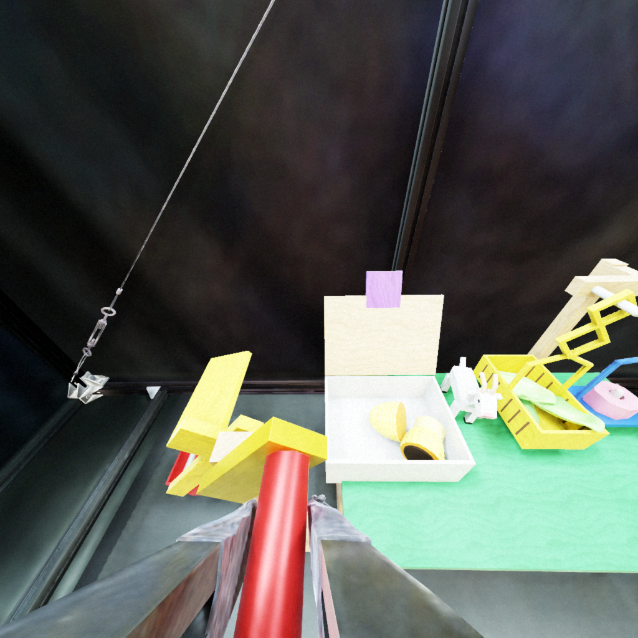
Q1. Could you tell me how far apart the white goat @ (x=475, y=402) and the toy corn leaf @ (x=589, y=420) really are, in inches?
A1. 3.8 inches.

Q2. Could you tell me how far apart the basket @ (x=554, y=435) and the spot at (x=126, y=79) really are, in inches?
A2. 19.7 inches.

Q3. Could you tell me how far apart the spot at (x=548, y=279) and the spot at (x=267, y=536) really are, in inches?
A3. 17.7 inches.

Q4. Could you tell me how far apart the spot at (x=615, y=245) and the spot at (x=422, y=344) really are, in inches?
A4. 12.0 inches.

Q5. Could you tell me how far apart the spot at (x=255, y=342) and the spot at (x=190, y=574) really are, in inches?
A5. 14.9 inches.

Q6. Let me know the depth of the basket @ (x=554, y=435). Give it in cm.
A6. 20.0 centimetres.

